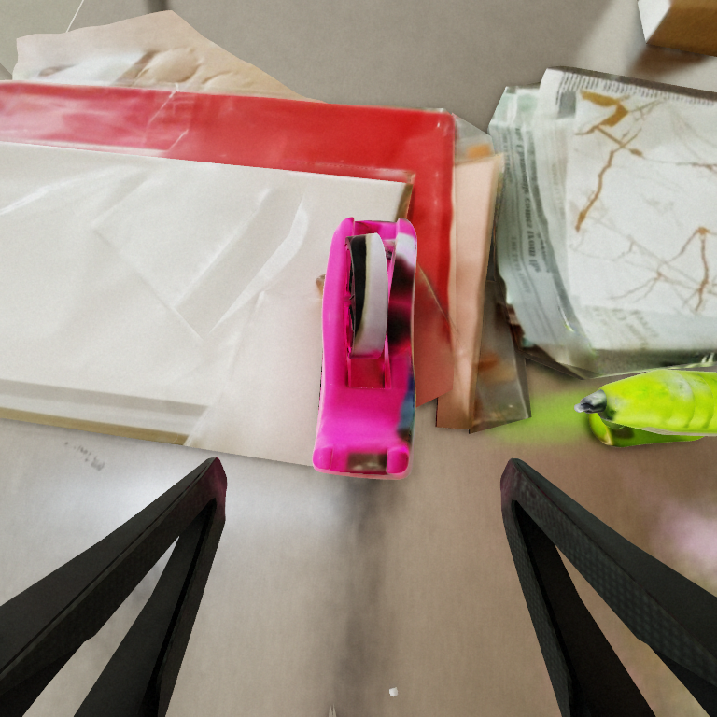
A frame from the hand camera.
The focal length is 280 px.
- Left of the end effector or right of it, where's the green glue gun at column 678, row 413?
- The green glue gun at column 678, row 413 is positioned to the gripper's right.
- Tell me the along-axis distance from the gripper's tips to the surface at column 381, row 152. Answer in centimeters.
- The approach depth from the fingertips to the surface at column 381, row 152 is about 35.0 cm.
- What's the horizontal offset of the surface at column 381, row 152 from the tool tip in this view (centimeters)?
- With respect to the gripper tips, the lateral displacement of the surface at column 381, row 152 is 2.6 cm right.
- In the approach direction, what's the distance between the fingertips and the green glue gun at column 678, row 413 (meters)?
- Projected onto the approach axis, the distance from the fingertips to the green glue gun at column 678, row 413 comes to 0.060 m.
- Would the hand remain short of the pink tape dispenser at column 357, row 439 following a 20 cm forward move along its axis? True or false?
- false
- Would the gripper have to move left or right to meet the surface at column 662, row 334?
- The surface at column 662, row 334 is positioned to the gripper's right.
